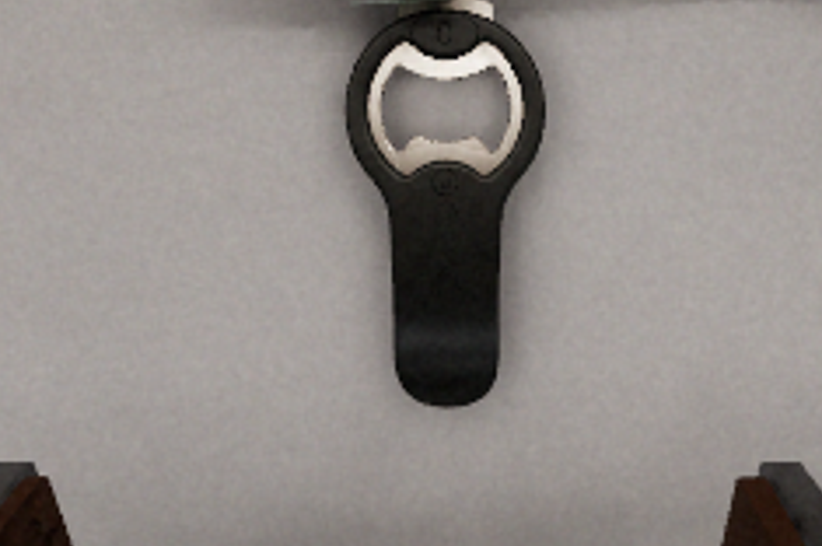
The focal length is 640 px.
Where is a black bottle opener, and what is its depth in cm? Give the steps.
Location: (435, 183)
Edge pixels: (445, 0), (445, 408)
Size in pixels = 408 - 0 = 408 px
Physical size ≈ 9.7 cm
Distance from the camera = focal length · physical size / size in pixels = 640 · 9.7 / 408 = 15.2 cm
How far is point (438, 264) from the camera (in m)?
0.15
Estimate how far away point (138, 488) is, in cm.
17.5
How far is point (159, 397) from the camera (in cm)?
17.0
